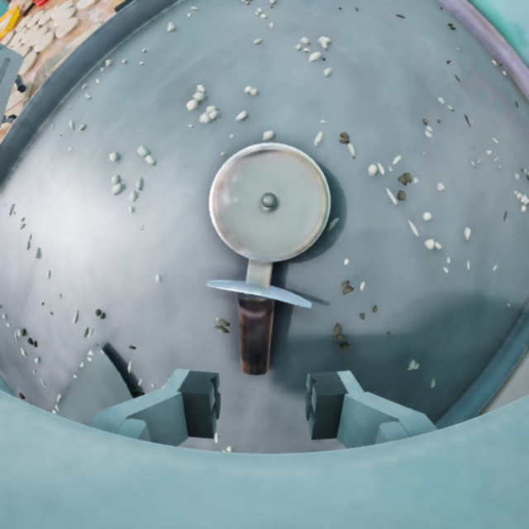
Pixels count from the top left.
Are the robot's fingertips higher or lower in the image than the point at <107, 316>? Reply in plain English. The robot's fingertips are lower in the image.
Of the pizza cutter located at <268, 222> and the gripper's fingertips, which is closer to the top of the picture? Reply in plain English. The pizza cutter located at <268, 222> is closer to the top edge than the gripper's fingertips.
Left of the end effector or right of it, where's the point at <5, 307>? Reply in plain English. To center on the point at <5, 307>, the arm must translate left.
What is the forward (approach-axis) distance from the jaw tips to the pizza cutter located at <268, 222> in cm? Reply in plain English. The fingertips would draw level with the pizza cutter located at <268, 222> after a forward move of 5.0 centimetres.
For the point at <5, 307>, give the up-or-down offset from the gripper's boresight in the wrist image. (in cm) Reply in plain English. According to the wrist camera, the point at <5, 307> sits relative to the claw's center line at 0.3 centimetres up.
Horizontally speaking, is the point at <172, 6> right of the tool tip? no
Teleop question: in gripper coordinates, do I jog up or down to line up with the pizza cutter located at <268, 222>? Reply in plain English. To aim directly at the pizza cutter located at <268, 222>, the end effector must shift, in its own frame, up.
